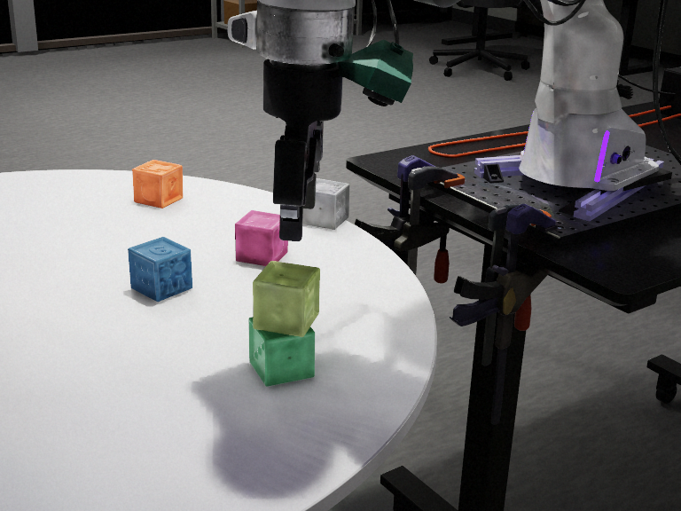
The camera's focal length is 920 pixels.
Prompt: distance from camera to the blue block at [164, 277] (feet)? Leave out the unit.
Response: 3.6

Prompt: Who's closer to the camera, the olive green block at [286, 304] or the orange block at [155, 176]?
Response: olive green block

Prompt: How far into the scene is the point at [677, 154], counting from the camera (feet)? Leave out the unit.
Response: 4.6

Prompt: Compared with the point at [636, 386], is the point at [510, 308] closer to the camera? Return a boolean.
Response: True

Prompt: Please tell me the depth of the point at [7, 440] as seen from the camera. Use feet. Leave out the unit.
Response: 2.7

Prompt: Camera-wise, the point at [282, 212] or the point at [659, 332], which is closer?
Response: point at [282, 212]

